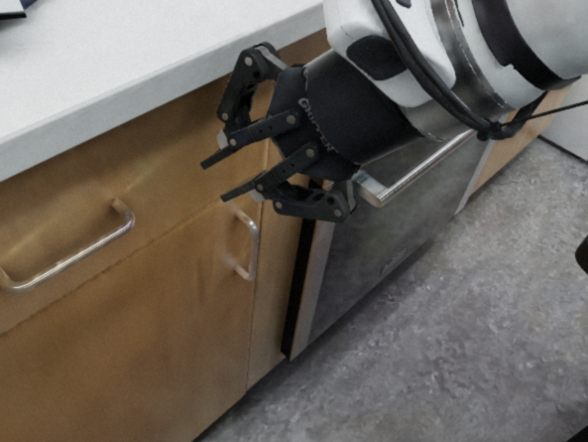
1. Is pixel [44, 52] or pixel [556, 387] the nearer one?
pixel [44, 52]
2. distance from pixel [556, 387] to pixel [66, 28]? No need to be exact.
122 cm
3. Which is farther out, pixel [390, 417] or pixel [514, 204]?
pixel [514, 204]
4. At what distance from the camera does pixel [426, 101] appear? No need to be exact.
29 cm
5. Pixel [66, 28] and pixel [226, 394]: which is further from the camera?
pixel [226, 394]
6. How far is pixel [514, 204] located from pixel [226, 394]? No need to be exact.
104 cm
